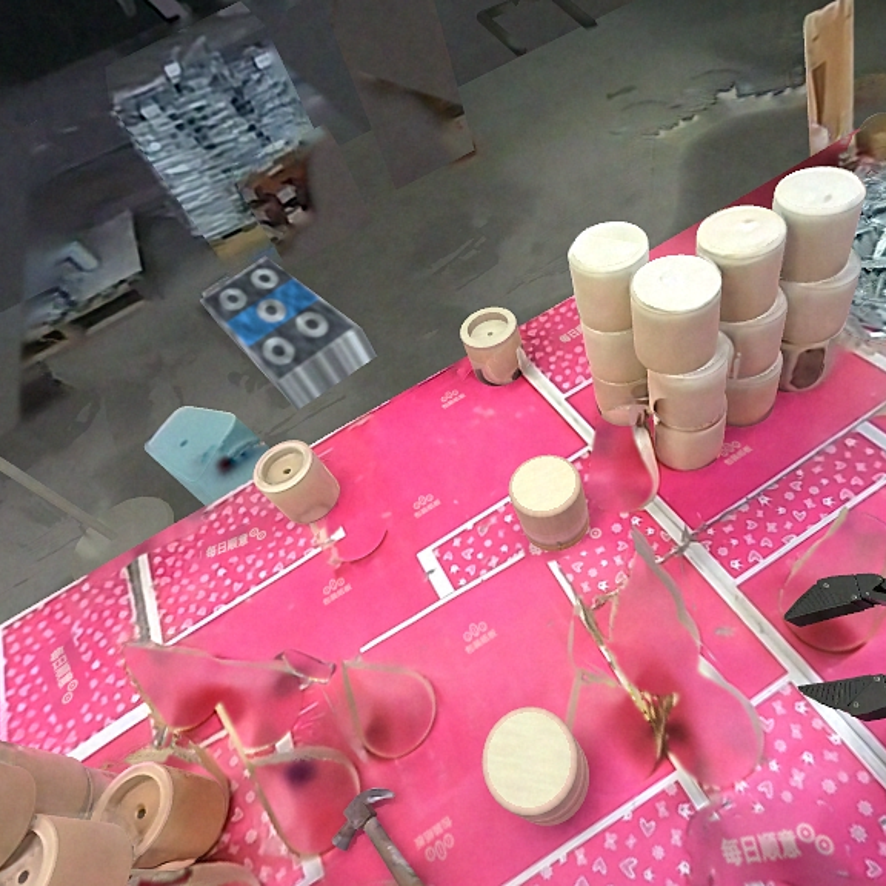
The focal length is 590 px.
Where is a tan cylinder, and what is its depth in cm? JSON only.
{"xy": [193, 819], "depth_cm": 85.1}
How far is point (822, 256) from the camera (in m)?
0.915
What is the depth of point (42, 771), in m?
0.796
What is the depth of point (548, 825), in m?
0.807
